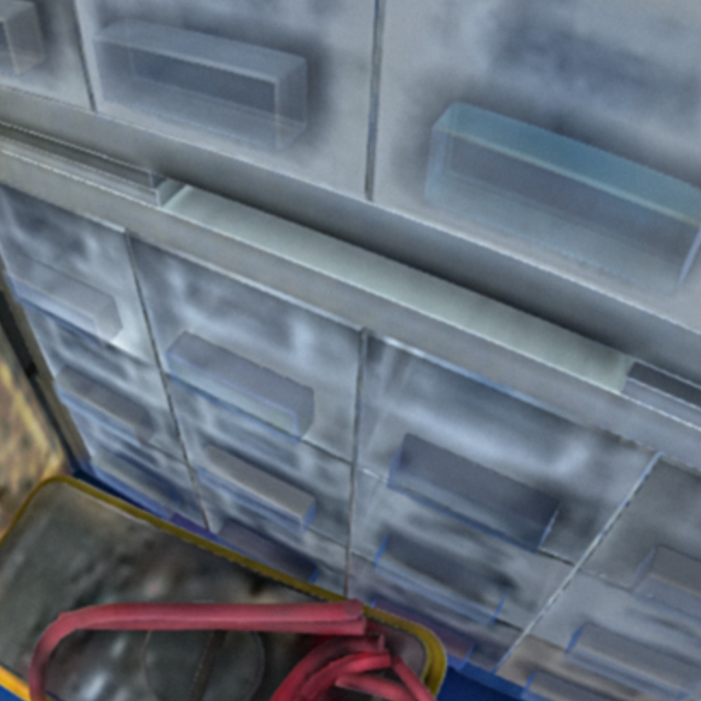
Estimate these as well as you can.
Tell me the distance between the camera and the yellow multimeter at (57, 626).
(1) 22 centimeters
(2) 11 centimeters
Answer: 1
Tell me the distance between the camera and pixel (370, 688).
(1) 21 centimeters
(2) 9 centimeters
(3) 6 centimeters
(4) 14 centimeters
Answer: 1
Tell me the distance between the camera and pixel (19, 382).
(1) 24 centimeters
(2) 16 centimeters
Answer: 1
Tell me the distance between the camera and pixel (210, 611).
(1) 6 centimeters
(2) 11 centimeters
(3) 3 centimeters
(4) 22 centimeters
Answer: 4
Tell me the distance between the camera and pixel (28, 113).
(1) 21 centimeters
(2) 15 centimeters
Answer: 2
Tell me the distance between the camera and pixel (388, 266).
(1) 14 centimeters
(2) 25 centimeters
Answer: 1
